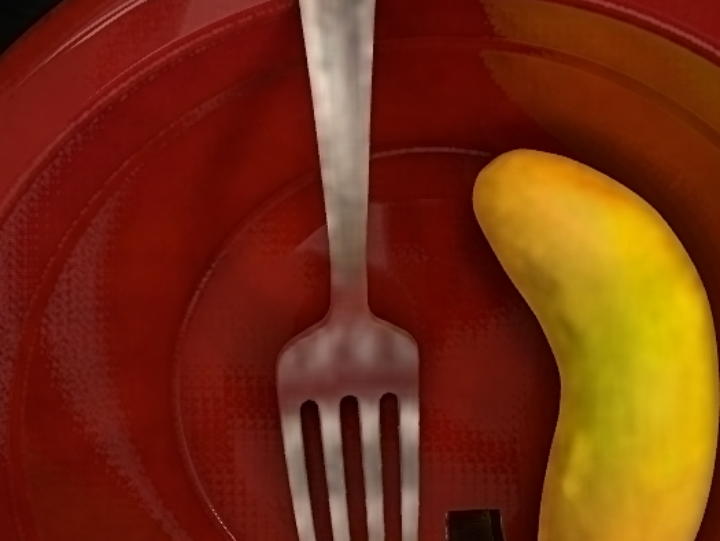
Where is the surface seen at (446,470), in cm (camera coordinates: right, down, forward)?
(1.6, 3.7, 24.1)

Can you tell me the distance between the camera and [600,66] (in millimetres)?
191

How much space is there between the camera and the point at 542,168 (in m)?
0.205

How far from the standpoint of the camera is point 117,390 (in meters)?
0.226

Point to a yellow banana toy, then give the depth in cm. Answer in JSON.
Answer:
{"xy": [641, 430], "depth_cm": 21.0}

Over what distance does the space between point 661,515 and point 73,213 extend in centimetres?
10.6

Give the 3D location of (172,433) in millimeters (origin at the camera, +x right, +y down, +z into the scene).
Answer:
(-35, 30, 240)

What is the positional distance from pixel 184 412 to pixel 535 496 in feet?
0.221

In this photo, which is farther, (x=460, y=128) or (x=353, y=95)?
(x=460, y=128)

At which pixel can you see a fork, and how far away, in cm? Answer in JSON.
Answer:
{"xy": [338, 29], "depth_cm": 17.2}

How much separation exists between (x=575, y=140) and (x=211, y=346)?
0.075 m

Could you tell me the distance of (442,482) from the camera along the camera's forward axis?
0.242m

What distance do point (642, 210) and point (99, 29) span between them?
8.8cm

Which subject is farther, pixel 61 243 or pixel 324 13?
pixel 61 243

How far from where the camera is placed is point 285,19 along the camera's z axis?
17.6 centimetres

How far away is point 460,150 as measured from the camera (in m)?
0.228

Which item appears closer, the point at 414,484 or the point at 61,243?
the point at 61,243

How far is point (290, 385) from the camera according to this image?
22.7cm

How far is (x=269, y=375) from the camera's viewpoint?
0.239 meters
